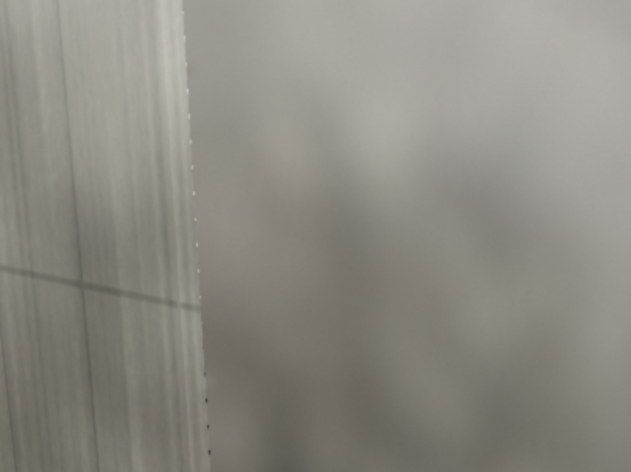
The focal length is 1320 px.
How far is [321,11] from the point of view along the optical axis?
128.3cm

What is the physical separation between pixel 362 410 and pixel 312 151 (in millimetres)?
279

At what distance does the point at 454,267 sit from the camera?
4.203ft

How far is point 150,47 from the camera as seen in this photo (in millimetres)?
1411

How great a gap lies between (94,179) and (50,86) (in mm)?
116

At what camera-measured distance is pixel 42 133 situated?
5.025 ft

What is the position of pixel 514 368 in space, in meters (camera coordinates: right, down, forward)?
(0.193, 0.128, 1.275)

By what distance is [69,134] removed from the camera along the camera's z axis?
151.0 centimetres

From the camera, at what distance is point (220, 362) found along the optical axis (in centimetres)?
148.1

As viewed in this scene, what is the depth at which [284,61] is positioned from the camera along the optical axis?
1323mm

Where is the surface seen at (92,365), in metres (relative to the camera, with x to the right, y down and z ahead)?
(-0.265, 0.154, 1.593)

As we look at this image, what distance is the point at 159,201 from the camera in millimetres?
1464

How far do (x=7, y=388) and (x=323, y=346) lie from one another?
499 millimetres

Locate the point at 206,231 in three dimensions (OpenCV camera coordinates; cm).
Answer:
(-11.8, -0.5, 143.9)

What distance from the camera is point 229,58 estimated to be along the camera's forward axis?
1.358 meters
